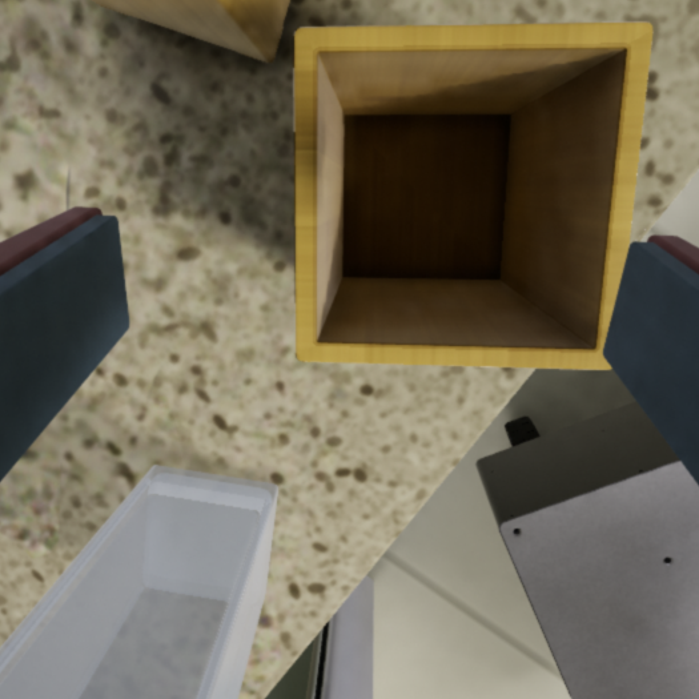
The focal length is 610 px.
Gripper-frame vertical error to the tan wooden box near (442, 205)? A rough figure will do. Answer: The gripper's vertical error to the tan wooden box near (442, 205), expressed in its own frame, is 3 cm down.
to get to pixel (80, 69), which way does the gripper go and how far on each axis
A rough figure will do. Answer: The move is 14 cm left, 2 cm up and 20 cm forward.
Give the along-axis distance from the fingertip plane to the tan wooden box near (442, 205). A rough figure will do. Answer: About 18 cm, forward only.
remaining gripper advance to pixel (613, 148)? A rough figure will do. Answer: 6 cm forward.
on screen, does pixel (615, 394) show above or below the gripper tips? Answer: Pixel (615, 394) appears below the gripper tips in the frame.
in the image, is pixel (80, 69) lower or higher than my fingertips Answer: In the image, pixel (80, 69) appears higher than the fingertips.
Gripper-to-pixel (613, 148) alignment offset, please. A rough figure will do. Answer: 6 cm right and 1 cm up, then it's aligned.
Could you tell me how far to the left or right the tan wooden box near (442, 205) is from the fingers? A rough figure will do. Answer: Close to 4 cm right.
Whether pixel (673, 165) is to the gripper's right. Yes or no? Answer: Yes
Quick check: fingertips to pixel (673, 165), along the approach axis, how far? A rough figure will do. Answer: About 19 cm, forward only.
